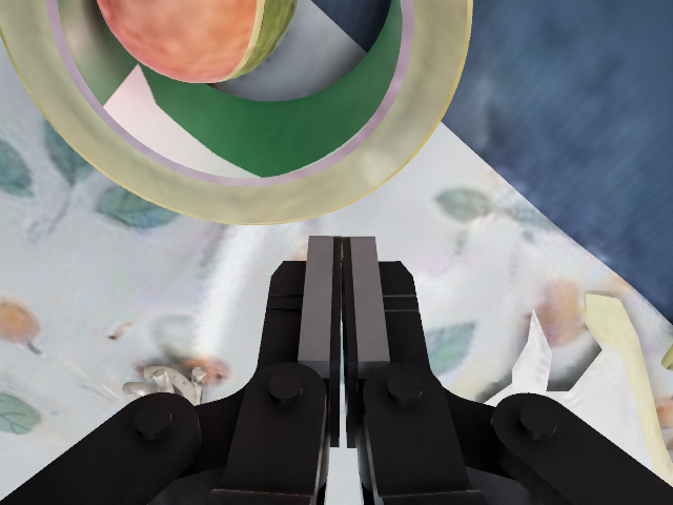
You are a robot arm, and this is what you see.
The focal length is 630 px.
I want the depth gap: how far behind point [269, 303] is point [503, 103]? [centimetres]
Depth difference is 8.0cm.
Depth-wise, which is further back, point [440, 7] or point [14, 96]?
I'd go with point [14, 96].
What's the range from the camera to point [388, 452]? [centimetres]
I'd say 8.5cm.
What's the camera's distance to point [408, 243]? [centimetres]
About 22.9cm from the camera.
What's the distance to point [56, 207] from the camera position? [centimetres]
Close to 22.5cm.
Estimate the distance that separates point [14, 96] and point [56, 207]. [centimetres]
Just about 4.2cm.
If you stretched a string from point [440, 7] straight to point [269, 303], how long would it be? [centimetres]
Somewhere around 7.1cm.
